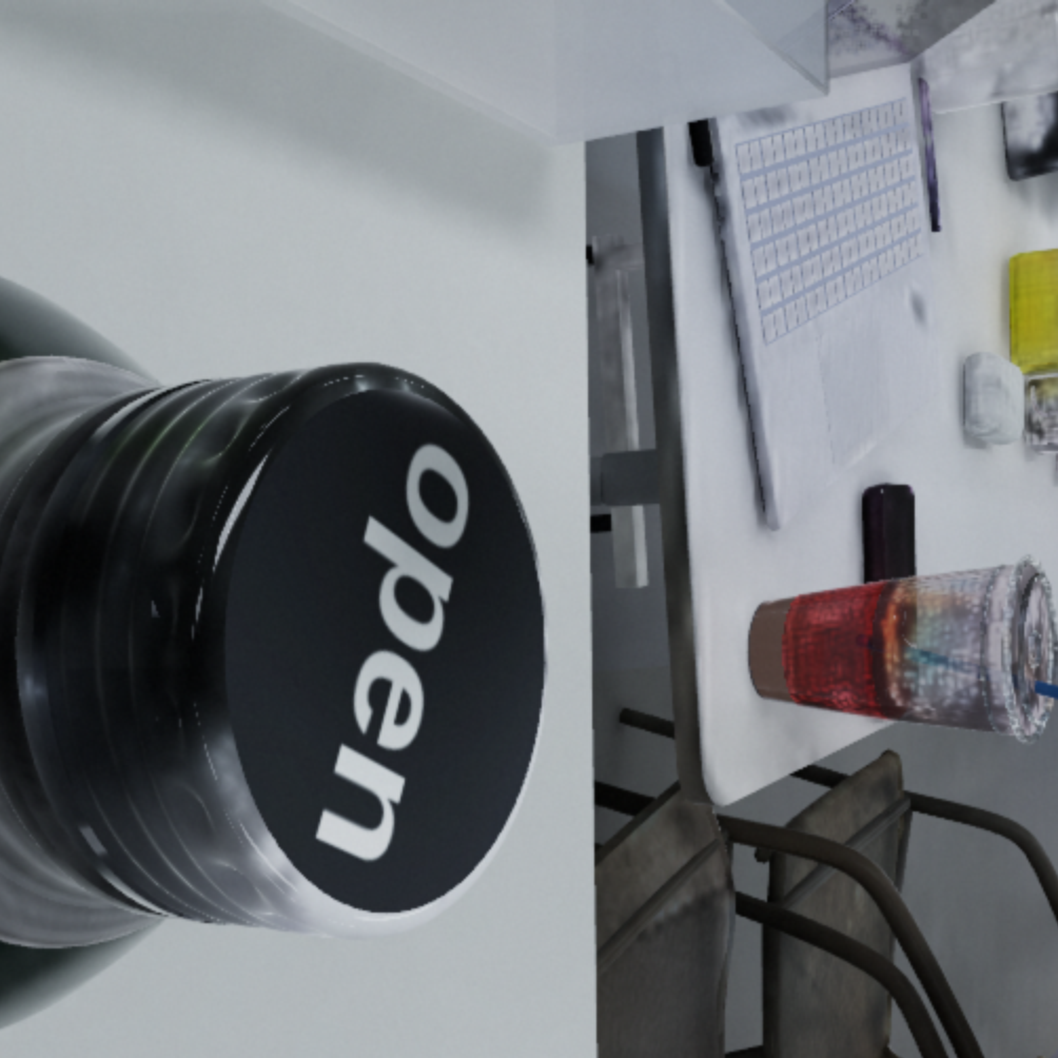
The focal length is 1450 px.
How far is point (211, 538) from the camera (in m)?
0.080
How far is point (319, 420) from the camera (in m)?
0.087
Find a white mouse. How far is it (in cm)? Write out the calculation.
Pixel: (989, 371)
Opposite edges: (993, 354), (993, 444)
Size in the image = 444 - 354 = 90 px
Actual size ≈ 7.8 cm
Depth = focal length * actual size / size in the image = 1450 * 7.8 / 90 = 125.7 cm
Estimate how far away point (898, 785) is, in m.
1.881
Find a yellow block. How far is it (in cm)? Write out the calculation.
Pixel: (1056, 340)
Opposite edges: (1047, 248), (1047, 374)
Size in the image = 374 - 248 = 126 px
Actual size ≈ 11.1 cm
Depth = focal length * actual size / size in the image = 1450 * 11.1 / 126 = 127.7 cm
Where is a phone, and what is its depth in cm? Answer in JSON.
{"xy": [890, 555], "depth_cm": 100.4}
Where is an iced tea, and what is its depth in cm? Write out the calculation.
Pixel: (976, 624)
Opposite edges: (971, 569), (977, 731)
Size in the image = sqrt((977 - 971)^2 + (731 - 569)^2) = 162 px
Actual size ≈ 8.7 cm
Depth = focal length * actual size / size in the image = 1450 * 8.7 / 162 = 77.9 cm
